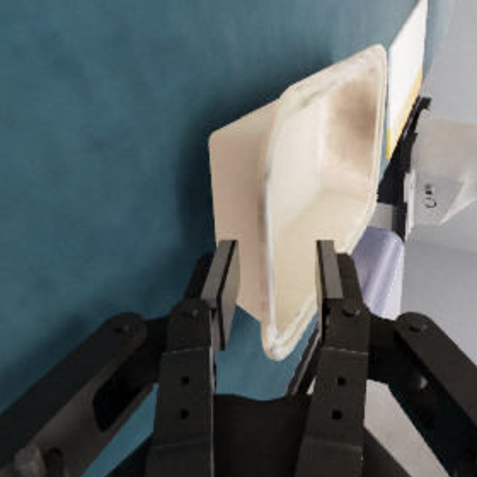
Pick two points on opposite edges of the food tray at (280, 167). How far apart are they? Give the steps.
Actual span ≈ 12.2 cm
Edge pixels: (277, 359), (300, 81)
Span in the image = √((300 − 277)² + (359 − 81)²) = 279 px
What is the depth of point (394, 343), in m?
0.129
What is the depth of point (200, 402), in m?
0.100
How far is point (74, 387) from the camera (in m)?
0.110
